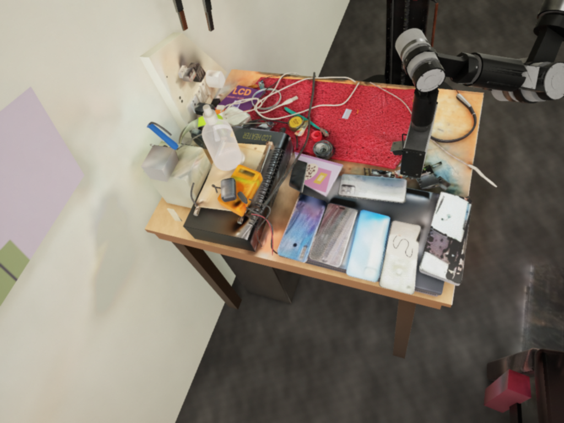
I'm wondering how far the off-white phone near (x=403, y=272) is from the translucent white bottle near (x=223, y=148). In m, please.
0.529 meters.
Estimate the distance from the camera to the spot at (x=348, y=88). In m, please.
1.373 meters.
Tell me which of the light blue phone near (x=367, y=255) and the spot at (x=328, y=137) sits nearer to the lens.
The light blue phone near (x=367, y=255).
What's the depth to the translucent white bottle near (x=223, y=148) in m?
1.086 meters.
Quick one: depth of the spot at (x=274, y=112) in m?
1.382 meters.
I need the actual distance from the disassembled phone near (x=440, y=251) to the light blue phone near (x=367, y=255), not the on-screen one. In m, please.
0.166 meters.
